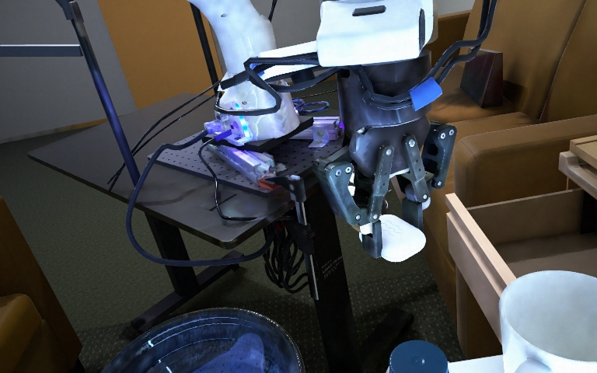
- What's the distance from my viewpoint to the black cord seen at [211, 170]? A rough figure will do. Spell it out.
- Ninety-three centimetres
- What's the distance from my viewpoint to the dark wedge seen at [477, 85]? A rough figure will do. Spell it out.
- One hundred eighty-five centimetres
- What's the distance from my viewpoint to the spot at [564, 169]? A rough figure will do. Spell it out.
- Eighty-five centimetres
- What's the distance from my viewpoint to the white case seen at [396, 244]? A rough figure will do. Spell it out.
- Forty centimetres
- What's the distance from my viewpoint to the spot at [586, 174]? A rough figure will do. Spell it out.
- Eighty-one centimetres
